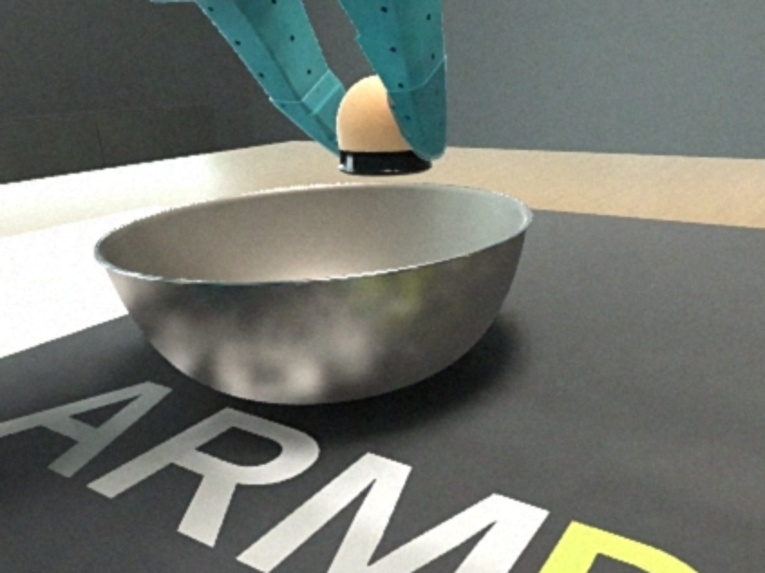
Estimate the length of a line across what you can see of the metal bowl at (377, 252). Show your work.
Real span ≈ 9.4 cm
Opposite edges: (125, 306), (513, 281)
Apparent span = √((513 - 125)² + (306 - 281)²) = 389 px
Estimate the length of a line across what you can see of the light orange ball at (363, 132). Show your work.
Real span ≈ 2.4 cm
Opposite edges: (343, 99), (392, 177)
Apparent span = √((392 - 343)² + (177 - 99)²) = 92 px
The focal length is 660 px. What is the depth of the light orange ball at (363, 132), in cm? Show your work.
Distance = focal length · real span / apparent span = 660 · 2.4 / 92 = 17.2 cm
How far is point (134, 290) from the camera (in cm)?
15.1
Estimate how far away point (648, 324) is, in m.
0.221
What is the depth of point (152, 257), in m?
0.204
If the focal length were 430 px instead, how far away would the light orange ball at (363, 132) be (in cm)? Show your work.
Distance = focal length · real span / apparent span = 430 · 2.4 / 92 = 11.2 cm
